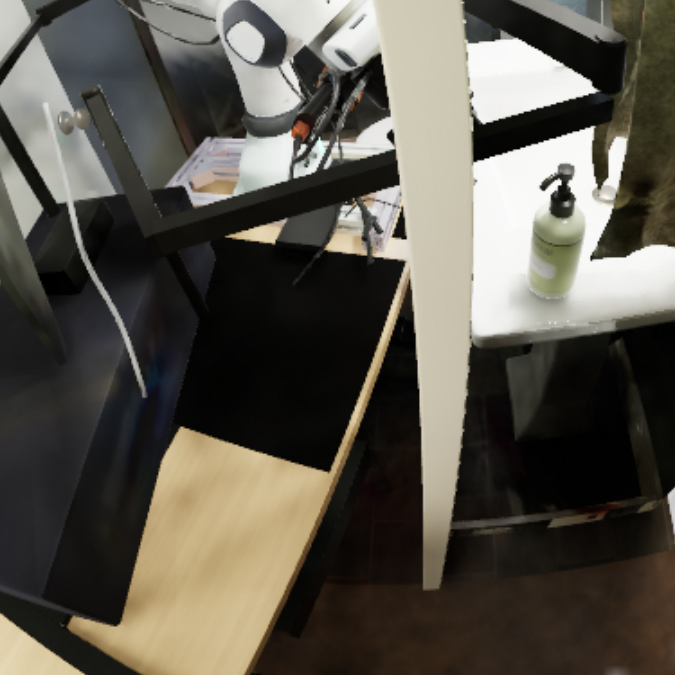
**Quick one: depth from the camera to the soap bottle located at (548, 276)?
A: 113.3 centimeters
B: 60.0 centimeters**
B

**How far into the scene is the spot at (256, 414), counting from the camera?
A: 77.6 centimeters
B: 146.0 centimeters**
A

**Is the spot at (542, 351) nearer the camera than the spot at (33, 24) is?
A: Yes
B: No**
B

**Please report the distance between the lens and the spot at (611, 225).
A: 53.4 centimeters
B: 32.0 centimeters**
A

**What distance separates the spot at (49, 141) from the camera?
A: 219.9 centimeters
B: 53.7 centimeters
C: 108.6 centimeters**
C

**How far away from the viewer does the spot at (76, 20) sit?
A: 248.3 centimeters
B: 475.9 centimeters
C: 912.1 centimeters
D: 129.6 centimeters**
D

